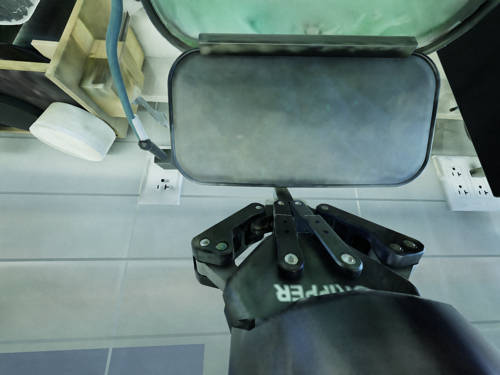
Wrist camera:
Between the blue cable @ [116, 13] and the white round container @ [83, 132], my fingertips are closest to the blue cable.
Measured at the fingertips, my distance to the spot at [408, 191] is 33.0cm.
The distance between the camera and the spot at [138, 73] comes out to 26.0cm.
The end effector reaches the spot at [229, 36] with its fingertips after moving 4.7cm to the left, 13.4cm up and 1.3cm forward.
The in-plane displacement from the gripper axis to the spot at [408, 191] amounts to 29.2cm to the right and 6.3cm down.
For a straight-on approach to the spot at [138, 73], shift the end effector 20.8cm to the left and 14.0cm up.
